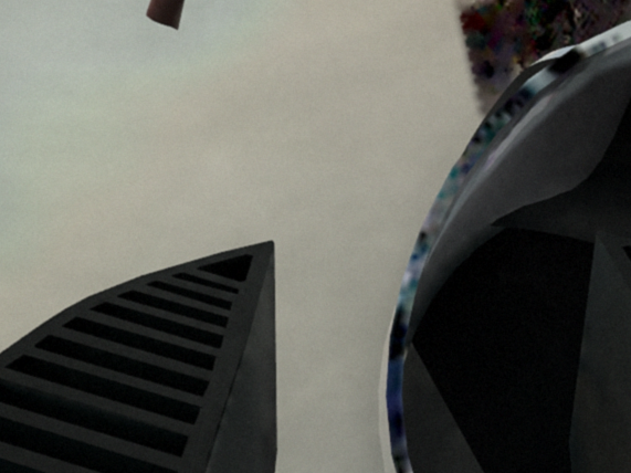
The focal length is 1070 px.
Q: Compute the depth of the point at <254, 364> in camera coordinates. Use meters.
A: around 0.085 meters
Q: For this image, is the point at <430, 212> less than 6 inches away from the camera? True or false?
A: true
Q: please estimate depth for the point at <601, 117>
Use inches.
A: around 4.7 inches
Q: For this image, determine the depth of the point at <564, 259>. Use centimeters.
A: around 19.5 centimeters
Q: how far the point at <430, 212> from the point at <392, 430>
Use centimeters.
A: around 2.1 centimeters
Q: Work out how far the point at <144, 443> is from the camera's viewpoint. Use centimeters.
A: around 7.1 centimeters
